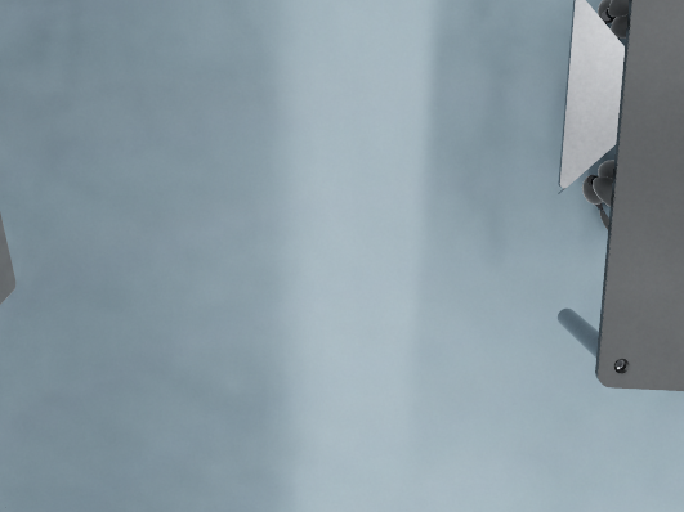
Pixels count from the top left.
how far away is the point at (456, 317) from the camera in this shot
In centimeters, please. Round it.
Approximately 98 cm.

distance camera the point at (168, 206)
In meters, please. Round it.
Looks like 0.97 m.

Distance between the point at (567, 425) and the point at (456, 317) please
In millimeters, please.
Around 198 mm, point to point.

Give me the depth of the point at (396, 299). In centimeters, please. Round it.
The depth is 98 cm.

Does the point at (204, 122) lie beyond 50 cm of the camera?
yes

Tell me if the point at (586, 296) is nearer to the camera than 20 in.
no

